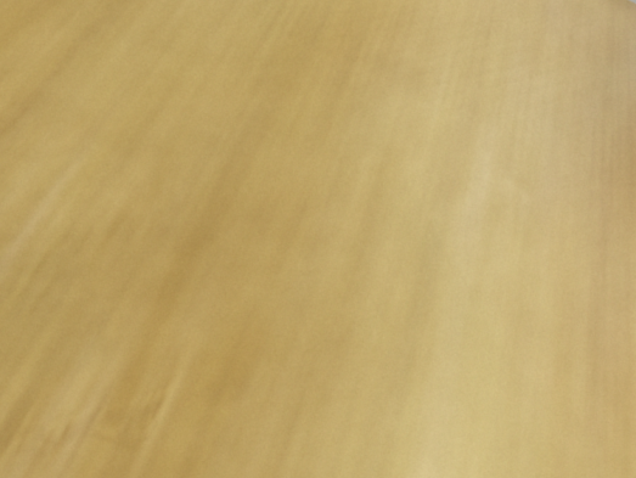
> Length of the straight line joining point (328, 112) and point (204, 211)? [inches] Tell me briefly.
The distance of point (328, 112) from point (204, 211) is about 4.2 inches.
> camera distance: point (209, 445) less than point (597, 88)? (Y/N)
Y
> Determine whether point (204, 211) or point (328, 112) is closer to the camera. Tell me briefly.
Between point (204, 211) and point (328, 112), the one more in the foreground is point (204, 211).
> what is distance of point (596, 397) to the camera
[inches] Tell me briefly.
Relative to the camera, point (596, 397) sits at a depth of 18.6 inches.
